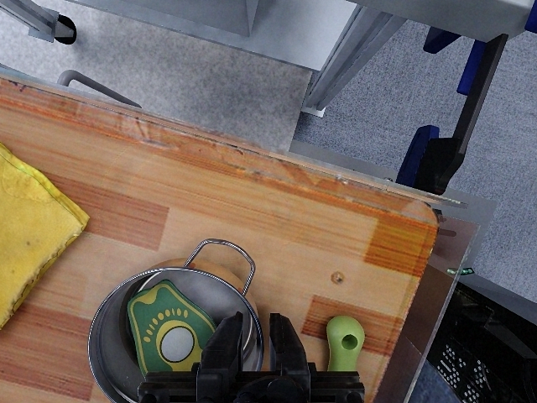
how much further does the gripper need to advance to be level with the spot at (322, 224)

Approx. 2.1 cm.

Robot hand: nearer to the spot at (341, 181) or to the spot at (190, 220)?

Looks like the spot at (190, 220).

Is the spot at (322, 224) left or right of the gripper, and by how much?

It's 4.3 cm to the right.

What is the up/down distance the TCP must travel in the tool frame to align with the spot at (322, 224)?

Target offset 6.1 cm up.

